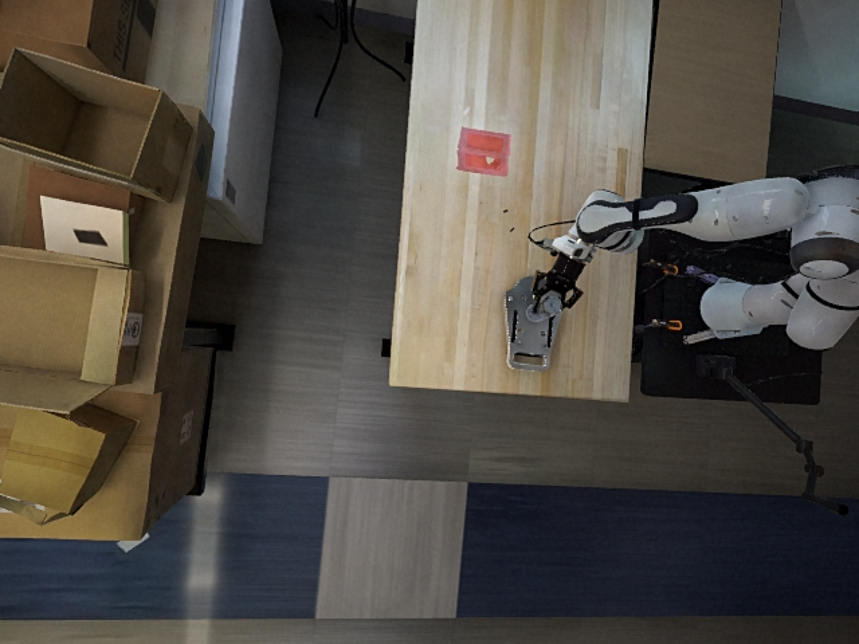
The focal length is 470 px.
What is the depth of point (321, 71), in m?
2.05
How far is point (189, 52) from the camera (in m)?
1.27
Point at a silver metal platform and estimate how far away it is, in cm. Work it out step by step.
Pixel: (513, 302)
Opposite edges: (504, 325), (559, 322)
Size in the image = √((559 − 504)² + (325 − 322)²) = 55 px
True size ≈ 17.0 cm
Distance = focal length × true size / size in the image = 470 × 17.0 / 55 = 145.3 cm
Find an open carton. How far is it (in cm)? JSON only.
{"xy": [74, 354], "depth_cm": 107.9}
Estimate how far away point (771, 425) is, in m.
2.39
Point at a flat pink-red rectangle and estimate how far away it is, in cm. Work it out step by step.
Pixel: (465, 132)
Opposite edges: (448, 147), (517, 156)
Size in the image = √((517 − 448)² + (156 − 147)²) = 70 px
True size ≈ 21.3 cm
Distance = focal length × true size / size in the image = 470 × 21.3 / 70 = 143.0 cm
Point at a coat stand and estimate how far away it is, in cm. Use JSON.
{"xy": [342, 7], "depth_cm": 162.3}
